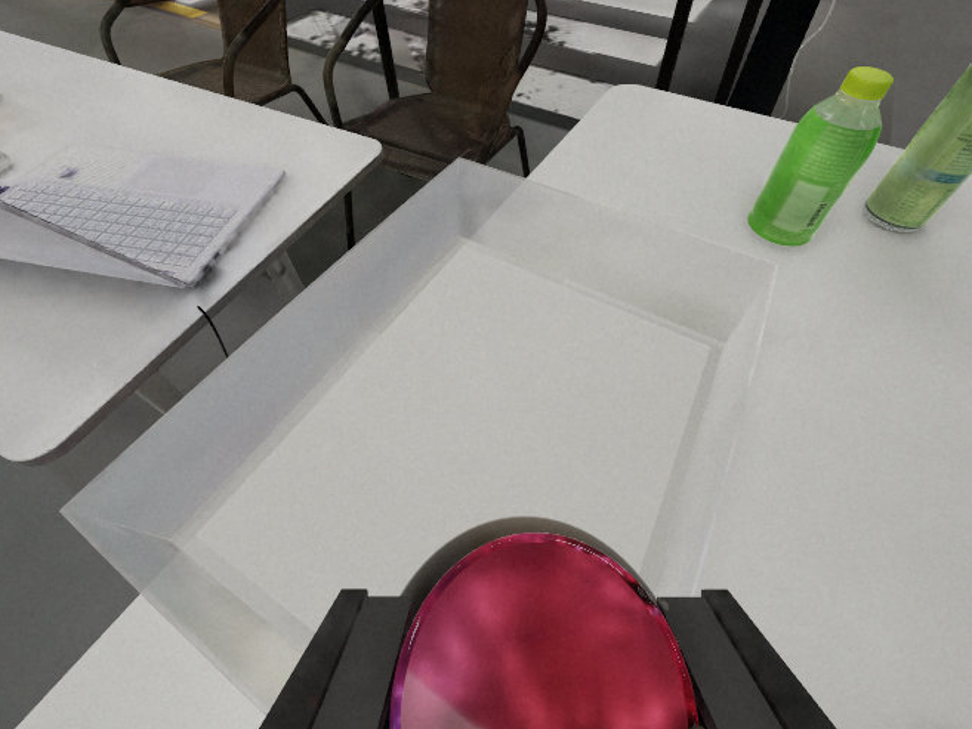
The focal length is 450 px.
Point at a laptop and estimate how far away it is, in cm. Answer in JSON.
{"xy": [61, 224], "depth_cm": 60.0}
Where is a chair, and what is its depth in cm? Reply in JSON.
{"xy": [453, 126], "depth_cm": 131.9}
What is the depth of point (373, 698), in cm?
5.5
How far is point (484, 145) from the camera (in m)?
1.10
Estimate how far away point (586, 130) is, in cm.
57.9
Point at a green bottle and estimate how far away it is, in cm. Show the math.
Pixel: (836, 127)
Edge pixels: (785, 144), (847, 186)
Size in pixels = sqrt((847 - 785)^2 + (186 - 144)^2) = 75 px
Actual size: about 6.1 cm
Depth = focal length * actual size / size in pixels = 450 * 6.1 / 75 = 36.6 cm
